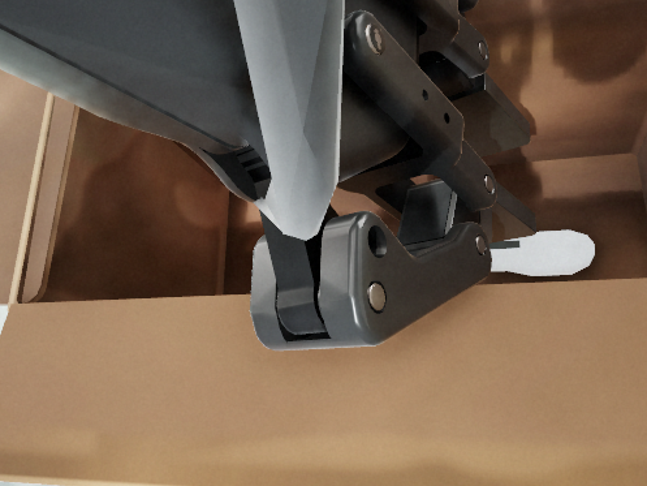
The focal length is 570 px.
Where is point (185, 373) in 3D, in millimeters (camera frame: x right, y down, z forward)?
(-36, 34, 148)

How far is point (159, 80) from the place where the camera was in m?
0.081

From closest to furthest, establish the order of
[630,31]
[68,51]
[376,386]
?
[68,51] < [376,386] < [630,31]

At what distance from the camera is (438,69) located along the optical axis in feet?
0.535

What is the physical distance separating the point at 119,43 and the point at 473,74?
111mm

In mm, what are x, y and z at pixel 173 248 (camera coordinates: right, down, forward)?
(-70, 3, 268)

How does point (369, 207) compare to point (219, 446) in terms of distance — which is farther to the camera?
point (369, 207)

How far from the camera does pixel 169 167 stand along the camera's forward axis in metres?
0.272

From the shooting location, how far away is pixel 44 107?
0.671 ft

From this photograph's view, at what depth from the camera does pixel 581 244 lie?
9.94 inches

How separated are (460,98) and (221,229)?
0.588ft

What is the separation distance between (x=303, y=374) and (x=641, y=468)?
7.4 centimetres

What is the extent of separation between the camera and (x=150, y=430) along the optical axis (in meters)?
0.143

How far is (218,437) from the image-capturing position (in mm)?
137

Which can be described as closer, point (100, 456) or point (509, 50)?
point (100, 456)

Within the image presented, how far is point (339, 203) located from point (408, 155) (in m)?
0.176

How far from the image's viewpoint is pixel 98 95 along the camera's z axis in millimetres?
85

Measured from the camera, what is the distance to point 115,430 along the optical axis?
0.146 m

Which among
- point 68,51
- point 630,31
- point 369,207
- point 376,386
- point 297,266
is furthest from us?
point 369,207

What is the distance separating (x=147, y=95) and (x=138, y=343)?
9.2 centimetres

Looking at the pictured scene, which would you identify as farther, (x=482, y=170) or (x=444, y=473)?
(x=482, y=170)

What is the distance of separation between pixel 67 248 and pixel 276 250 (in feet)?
0.415

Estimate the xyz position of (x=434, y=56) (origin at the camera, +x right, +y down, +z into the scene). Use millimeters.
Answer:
(31, -53, 163)
